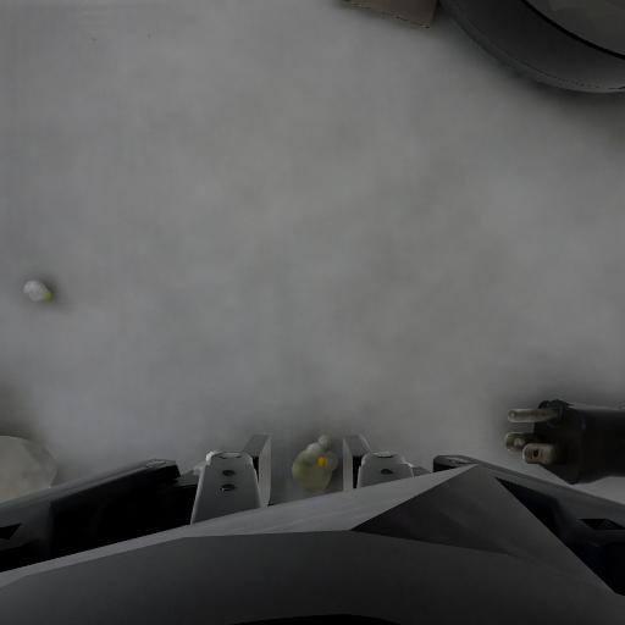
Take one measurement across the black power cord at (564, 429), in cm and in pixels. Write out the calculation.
Physical size ≈ 2.8 cm
Endpoints: (564, 401), (564, 482)
Size in the image = 482 - 401 = 81 px
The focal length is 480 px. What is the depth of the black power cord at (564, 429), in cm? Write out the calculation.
Distance from the camera = focal length × physical size / size in the image = 480 × 2.8 / 81 = 16.6 cm
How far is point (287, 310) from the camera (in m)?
0.180
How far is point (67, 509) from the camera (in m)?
0.095
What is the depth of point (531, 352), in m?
0.186
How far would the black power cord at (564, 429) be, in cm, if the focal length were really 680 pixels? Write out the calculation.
Distance from the camera = focal length × physical size / size in the image = 680 × 2.8 / 81 = 23.5 cm
